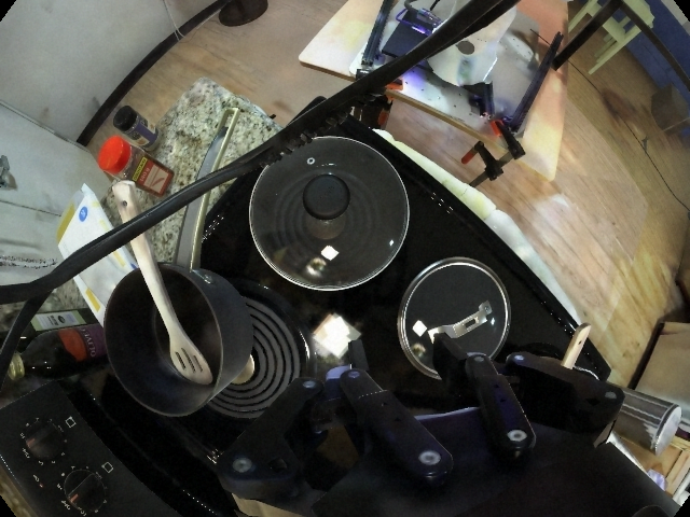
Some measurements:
Prompt: How far off is the wooden spoon at (x=161, y=296) from whoever took this picture? Round it.
Response: Roughly 27 centimeters.

Prompt: Give the 3D distance separating point (x=542, y=403) and the wooden utensil at (x=579, y=334). Round it.
Response: Roughly 23 centimeters.

Prompt: Give the depth of the dark bottle at (x=52, y=363) relative to the camera. Round it.
Response: Roughly 24 centimeters.

Prompt: Give me the range from the camera to the clear lid at (x=335, y=243). Round it.
Response: Roughly 34 centimeters.

